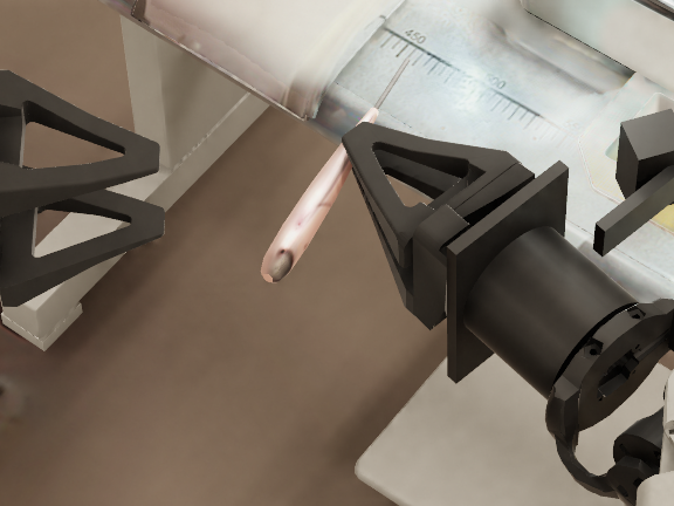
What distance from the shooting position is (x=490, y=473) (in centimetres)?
190.6

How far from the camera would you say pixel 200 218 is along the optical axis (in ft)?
6.969

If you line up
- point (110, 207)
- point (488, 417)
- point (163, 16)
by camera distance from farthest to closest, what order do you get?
point (488, 417) → point (163, 16) → point (110, 207)

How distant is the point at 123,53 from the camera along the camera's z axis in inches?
87.85

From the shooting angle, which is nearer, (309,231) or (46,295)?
(309,231)

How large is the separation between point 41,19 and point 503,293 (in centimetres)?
131.5

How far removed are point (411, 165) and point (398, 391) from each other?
37.34 inches

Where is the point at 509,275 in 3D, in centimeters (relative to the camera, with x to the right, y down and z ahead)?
(7.3, 1.0, 100.9)

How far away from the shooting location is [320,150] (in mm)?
2165

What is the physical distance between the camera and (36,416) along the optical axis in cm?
201.1

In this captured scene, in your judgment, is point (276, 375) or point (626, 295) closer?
point (626, 295)

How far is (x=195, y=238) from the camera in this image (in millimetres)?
2112

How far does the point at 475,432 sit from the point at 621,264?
0.767 metres

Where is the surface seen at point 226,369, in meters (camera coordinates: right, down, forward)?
(-0.094, 0.099, 2.035)

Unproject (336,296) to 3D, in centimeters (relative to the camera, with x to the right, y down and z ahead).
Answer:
(-0.1, 3.8, 207.5)

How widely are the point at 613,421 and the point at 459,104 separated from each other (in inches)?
29.57

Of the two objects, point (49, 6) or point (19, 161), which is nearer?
point (19, 161)

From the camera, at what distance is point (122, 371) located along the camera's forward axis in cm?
203.4

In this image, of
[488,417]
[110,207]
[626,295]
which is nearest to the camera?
[626,295]

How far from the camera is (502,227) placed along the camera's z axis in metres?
1.001

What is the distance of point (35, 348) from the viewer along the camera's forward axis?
6.721 feet

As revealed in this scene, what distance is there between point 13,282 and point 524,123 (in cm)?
29.3

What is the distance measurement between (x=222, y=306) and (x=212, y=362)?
0.057m
